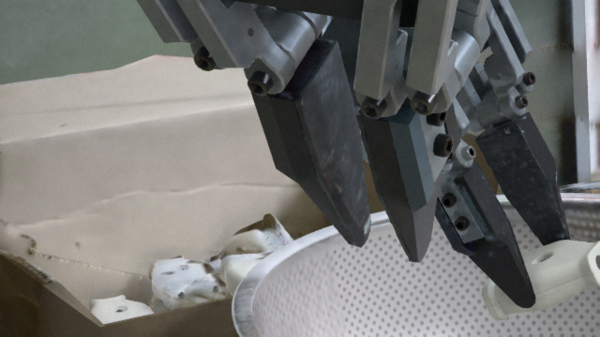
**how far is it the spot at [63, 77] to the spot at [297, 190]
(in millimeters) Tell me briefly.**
Around 157 mm, point to point.

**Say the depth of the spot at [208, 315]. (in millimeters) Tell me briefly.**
726 mm, roughly.

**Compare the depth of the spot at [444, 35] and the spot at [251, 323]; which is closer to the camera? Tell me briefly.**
The nearer one is the spot at [444, 35].

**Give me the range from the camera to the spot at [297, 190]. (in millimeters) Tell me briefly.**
It's roughly 930 mm from the lens.

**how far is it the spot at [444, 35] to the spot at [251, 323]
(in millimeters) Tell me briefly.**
Approximately 329 mm.

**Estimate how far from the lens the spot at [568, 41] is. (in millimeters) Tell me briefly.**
Roughly 2098 mm.

